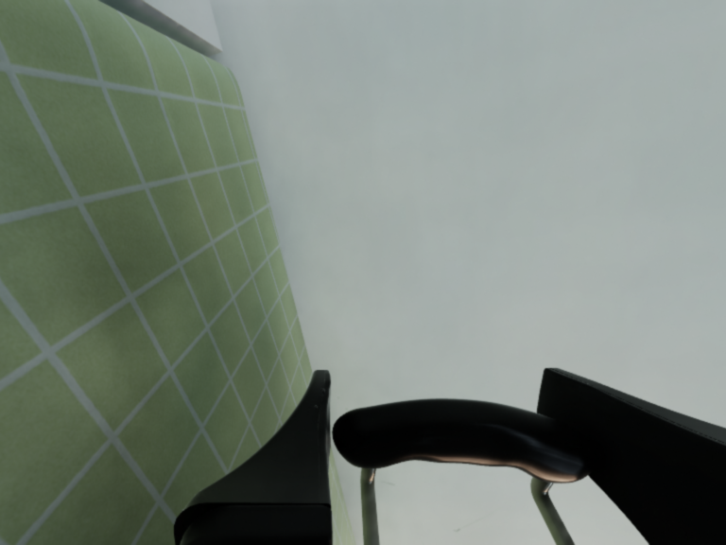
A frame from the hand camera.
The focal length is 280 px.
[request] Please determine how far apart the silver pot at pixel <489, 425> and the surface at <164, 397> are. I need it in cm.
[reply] Around 15.1 centimetres
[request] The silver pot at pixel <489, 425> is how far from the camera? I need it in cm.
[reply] Around 9.2 centimetres
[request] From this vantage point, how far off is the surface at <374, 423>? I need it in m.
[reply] Around 0.090 metres
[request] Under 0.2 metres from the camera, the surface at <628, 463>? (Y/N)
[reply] Y
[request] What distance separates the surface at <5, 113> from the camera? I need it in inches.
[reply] Around 3.0 inches
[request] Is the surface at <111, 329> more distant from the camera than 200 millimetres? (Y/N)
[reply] N
